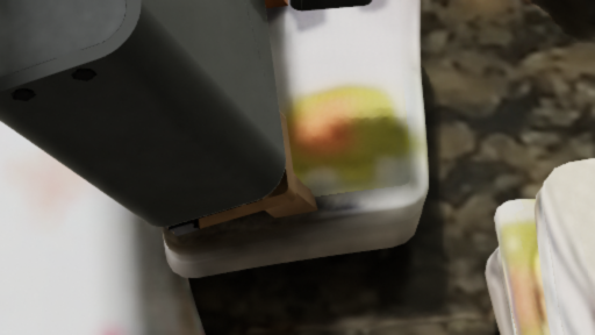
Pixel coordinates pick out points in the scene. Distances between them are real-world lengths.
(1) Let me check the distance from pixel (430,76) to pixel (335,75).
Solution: 69 mm
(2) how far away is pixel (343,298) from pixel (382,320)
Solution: 15 mm
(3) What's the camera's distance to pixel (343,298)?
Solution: 488 mm
